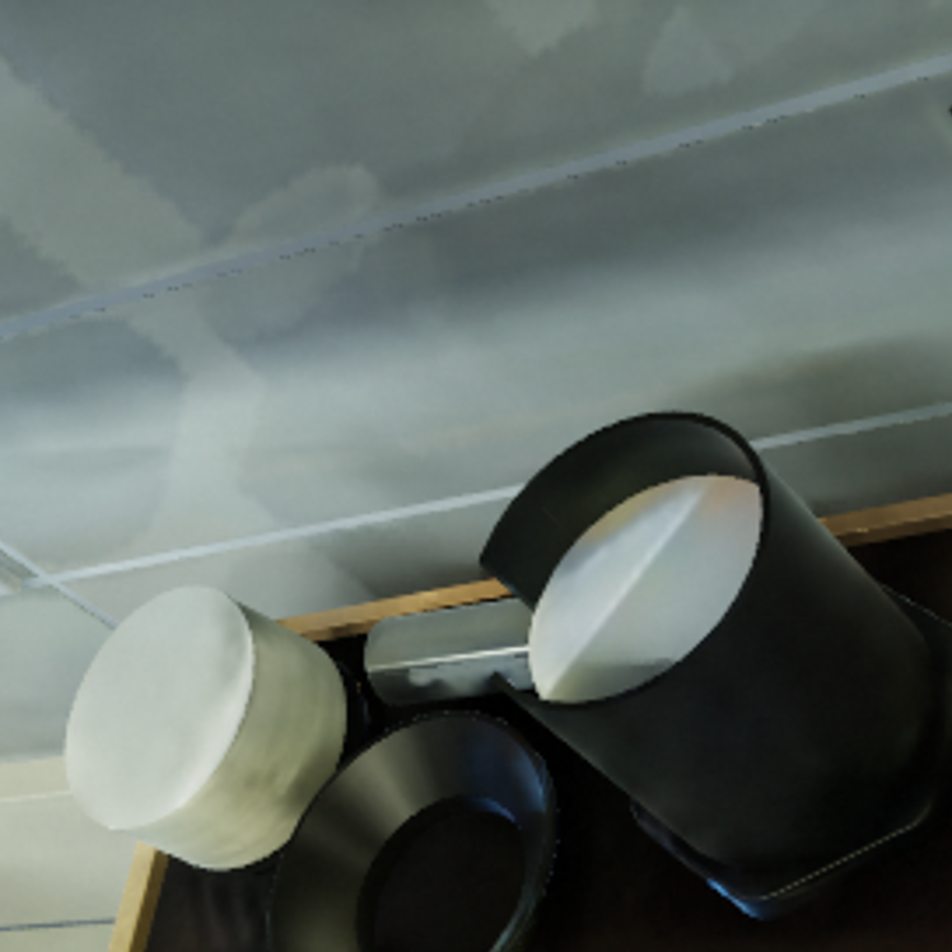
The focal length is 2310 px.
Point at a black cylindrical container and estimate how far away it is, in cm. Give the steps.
Pixel: (859, 757)
Edge pixels: (619, 786), (837, 542)
Size in the image = √((837 − 619)² + (786 − 542)²) = 327 px
True size ≈ 6.5 cm
Distance = focal length × true size / size in the image = 2310 × 6.5 / 327 = 45.9 cm
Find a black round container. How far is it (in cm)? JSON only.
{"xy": [404, 782], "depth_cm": 54.9}
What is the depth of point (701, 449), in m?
0.465
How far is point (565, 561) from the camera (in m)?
0.482
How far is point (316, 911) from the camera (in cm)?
54.3
